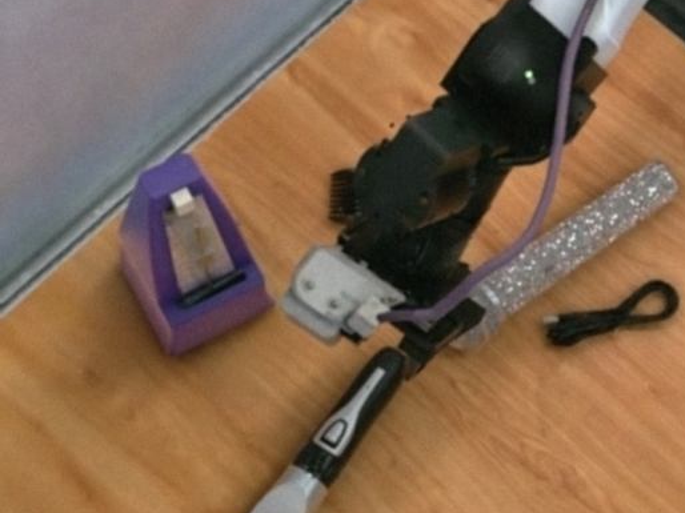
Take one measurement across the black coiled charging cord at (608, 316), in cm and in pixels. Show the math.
Physical span ≈ 11.3 cm
Edge pixels: (546, 337), (678, 293)
Span in the image = sqrt((678 - 546)^2 + (337 - 293)^2) = 139 px
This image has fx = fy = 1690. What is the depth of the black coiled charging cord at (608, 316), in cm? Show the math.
Distance = focal length * physical span / span in the image = 1690 * 11.3 / 139 = 137.4 cm
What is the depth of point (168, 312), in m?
1.261
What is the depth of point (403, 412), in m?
1.314
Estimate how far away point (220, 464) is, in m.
1.288
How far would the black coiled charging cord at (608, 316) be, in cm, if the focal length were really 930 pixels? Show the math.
Distance = focal length * physical span / span in the image = 930 * 11.3 / 139 = 75.6 cm
